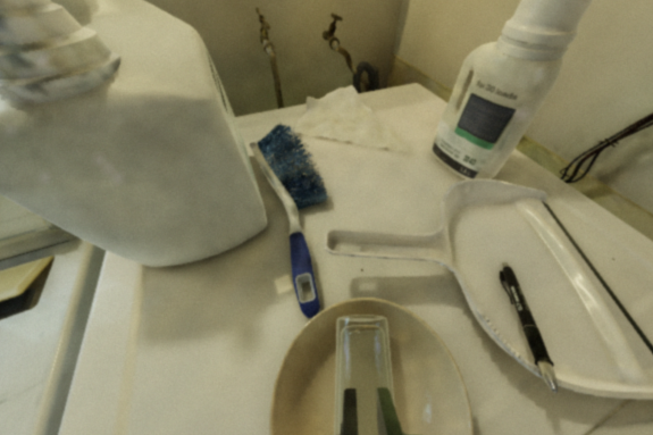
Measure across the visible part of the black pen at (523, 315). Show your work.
Real span ≈ 13.4 cm
Edge pixels: (502, 265), (557, 392)
Span in pixels = √((557 - 502)² + (392 - 265)²) = 138 px
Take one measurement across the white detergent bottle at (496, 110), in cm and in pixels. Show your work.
Real span ≈ 11.7 cm
Edge pixels: (453, 92), (529, 124)
Span in pixels = √((529 - 453)² + (124 - 92)²) = 82 px
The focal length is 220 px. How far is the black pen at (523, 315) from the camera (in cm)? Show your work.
Distance from the camera = focal length · real span / span in pixels = 220 · 13.4 / 138 = 21.4 cm
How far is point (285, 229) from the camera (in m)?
0.302
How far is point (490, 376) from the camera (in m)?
0.204
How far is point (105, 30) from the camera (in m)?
0.153
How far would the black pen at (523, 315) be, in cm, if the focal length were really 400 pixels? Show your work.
Distance from the camera = focal length · real span / span in pixels = 400 · 13.4 / 138 = 38.8 cm
